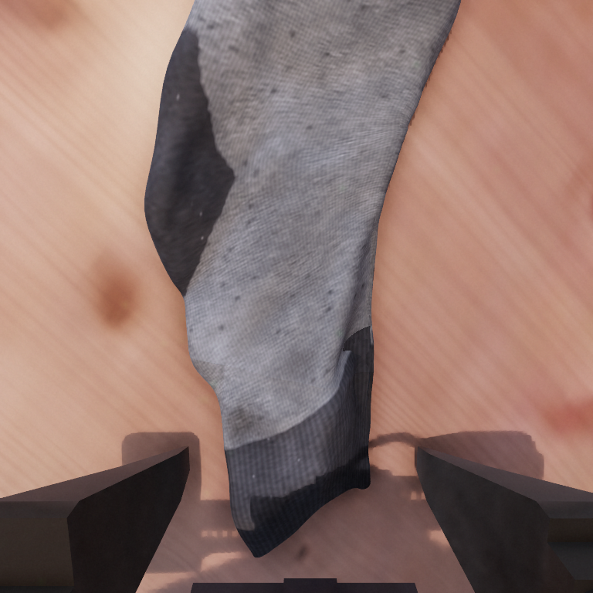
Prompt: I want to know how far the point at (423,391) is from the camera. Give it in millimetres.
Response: I'd estimate 188 millimetres.

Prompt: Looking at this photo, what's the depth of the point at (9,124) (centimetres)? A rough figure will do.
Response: Maybe 17 centimetres.

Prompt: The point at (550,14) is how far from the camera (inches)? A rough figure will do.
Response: 6 inches.

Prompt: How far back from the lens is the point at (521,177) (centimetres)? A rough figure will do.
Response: About 17 centimetres from the camera.

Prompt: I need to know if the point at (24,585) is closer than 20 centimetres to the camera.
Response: yes

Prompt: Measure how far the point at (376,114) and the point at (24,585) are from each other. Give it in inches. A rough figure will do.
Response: Best guess: 6 inches.

